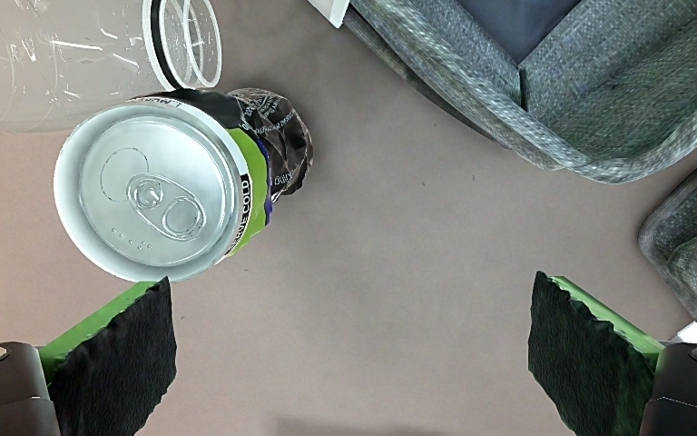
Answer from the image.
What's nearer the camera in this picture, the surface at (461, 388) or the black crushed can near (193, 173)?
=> The black crushed can near (193, 173)
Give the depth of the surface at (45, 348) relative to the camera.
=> 6.9 cm
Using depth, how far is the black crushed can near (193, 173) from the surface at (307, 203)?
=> 13.7 cm
